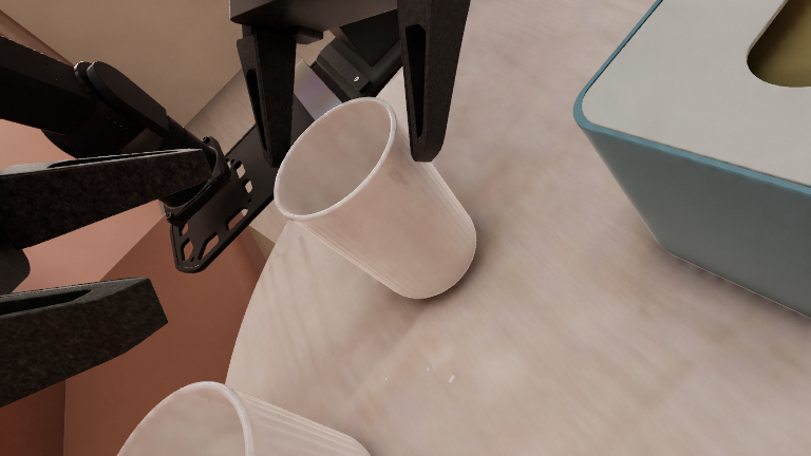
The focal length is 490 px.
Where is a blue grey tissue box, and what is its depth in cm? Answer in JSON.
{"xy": [752, 216], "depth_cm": 14.9}
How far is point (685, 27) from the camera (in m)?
0.17
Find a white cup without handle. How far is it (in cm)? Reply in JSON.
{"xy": [408, 236], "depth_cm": 23.7}
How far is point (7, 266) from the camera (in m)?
0.17
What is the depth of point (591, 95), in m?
0.18
